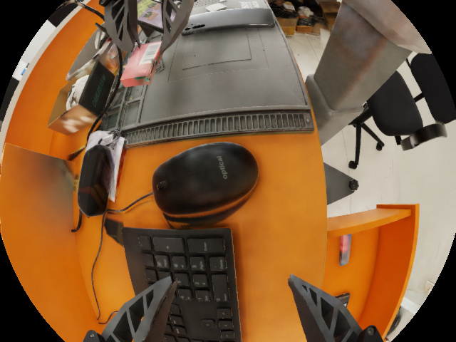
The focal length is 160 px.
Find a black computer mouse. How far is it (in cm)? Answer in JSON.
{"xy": [197, 186], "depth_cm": 12.7}
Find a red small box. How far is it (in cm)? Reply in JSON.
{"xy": [144, 56], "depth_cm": 9.5}
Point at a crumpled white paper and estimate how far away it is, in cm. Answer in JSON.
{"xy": [119, 147], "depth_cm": 18.1}
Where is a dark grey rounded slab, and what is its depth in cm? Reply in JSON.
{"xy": [214, 19], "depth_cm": 19.9}
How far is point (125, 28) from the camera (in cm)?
7.6
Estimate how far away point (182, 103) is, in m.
0.184
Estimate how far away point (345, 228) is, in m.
0.163
